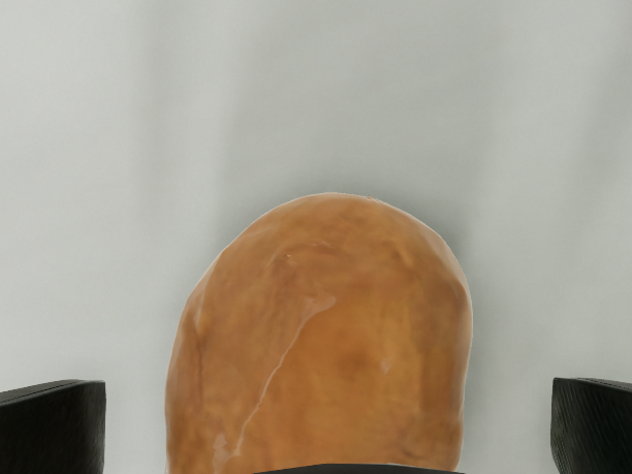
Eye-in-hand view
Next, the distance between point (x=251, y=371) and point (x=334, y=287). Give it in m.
Best guess: 0.020 m.
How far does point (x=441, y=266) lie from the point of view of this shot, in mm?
I'd estimate 92 mm.
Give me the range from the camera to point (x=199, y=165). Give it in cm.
13.4 cm.
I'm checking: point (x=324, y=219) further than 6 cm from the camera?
Yes
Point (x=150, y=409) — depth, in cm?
14.4 cm, roughly.
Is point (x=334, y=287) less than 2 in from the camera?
No
